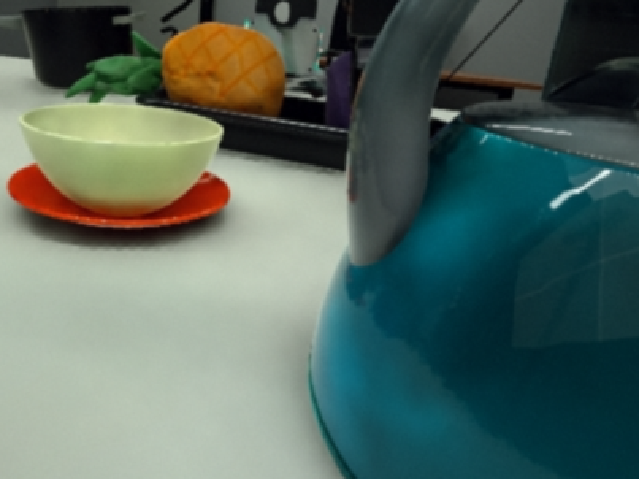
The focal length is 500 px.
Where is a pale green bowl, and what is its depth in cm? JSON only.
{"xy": [113, 162], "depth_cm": 17.6}
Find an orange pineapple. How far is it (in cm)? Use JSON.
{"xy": [243, 86], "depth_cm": 35.3}
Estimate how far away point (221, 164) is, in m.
0.328
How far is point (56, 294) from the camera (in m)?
0.158
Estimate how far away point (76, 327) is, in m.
0.143
